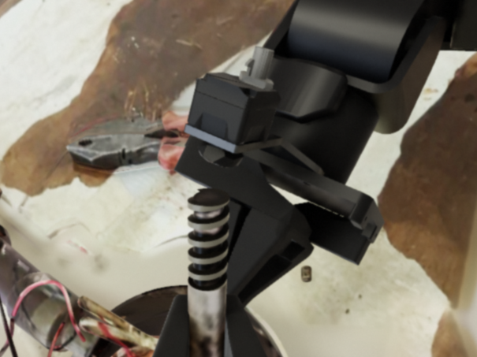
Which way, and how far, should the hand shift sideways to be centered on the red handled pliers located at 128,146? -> Around 6.0 cm left.
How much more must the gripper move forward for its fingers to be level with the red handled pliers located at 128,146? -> Estimated 31.0 cm.
